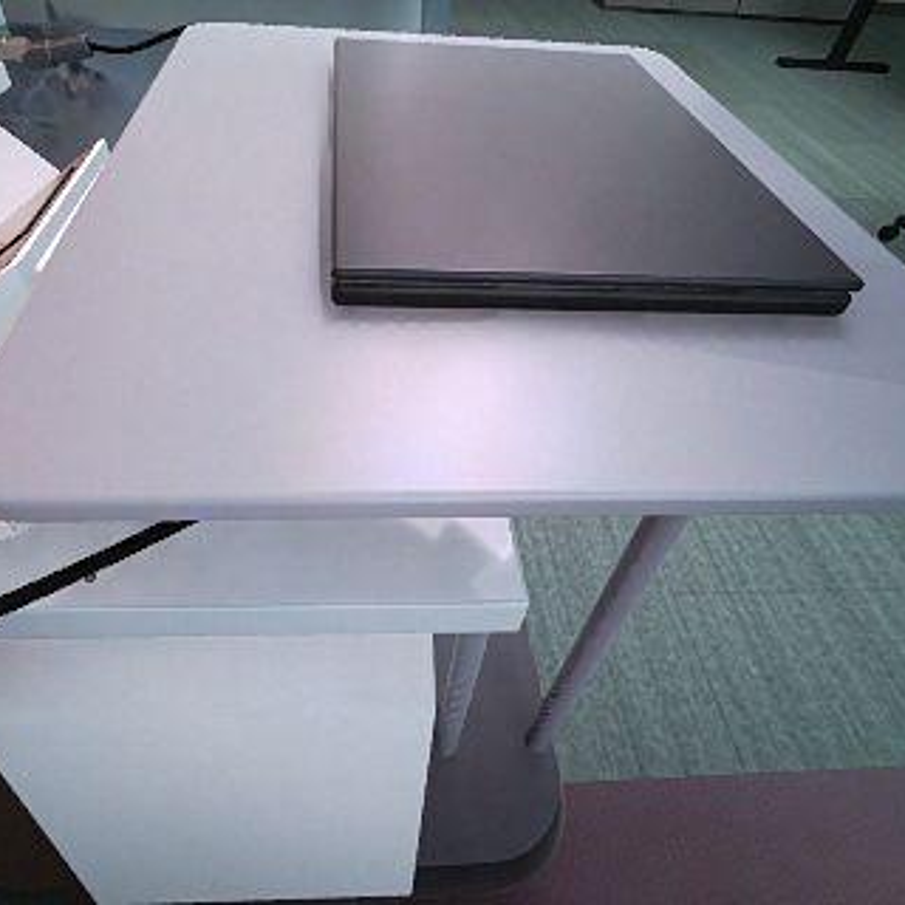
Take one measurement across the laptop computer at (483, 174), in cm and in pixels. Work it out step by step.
Actual span ≈ 22.8 cm
Endpoints: (331, 172), (760, 180)
Span in pixels = √((760 - 331)² + (180 - 172)²) = 429 px
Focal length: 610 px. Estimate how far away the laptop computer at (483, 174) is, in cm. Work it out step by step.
Depth = focal length × actual span / span in pixels = 610 × 22.8 / 429 = 32.4 cm
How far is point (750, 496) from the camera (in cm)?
20.3
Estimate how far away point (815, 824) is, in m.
0.87
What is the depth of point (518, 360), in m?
0.24
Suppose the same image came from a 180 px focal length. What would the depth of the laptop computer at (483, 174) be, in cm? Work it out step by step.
Depth = focal length × actual span / span in pixels = 180 × 22.8 / 429 = 9.6 cm
